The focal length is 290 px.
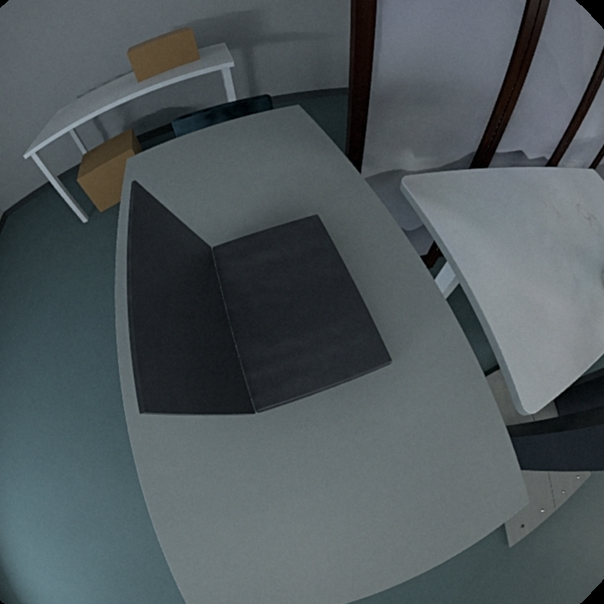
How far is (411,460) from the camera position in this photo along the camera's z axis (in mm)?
360

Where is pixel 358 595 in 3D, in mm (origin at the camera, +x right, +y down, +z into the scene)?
(91, 439, 262)

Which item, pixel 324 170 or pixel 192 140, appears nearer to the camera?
pixel 324 170

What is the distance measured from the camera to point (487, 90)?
50.7cm

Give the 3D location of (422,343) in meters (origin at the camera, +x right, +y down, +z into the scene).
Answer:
(0.199, 0.068, 0.439)

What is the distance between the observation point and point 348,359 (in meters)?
0.420

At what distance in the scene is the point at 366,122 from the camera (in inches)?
22.08

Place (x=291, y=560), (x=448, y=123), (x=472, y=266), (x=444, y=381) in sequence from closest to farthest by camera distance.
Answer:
1. (x=291, y=560)
2. (x=444, y=381)
3. (x=472, y=266)
4. (x=448, y=123)

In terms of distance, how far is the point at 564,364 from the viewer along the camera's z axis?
0.417 m

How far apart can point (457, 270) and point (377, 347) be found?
10.56 inches

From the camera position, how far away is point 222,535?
31.5 centimetres

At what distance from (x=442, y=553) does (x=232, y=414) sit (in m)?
0.396

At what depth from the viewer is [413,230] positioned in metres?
1.041

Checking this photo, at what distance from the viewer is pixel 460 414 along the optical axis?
384 millimetres

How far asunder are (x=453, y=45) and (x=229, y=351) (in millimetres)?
790

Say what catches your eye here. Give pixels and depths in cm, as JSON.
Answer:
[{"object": "laptop computer", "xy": [178, 361], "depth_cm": 28.2}]

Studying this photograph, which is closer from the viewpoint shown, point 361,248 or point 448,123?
point 361,248

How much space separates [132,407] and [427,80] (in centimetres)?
91.0
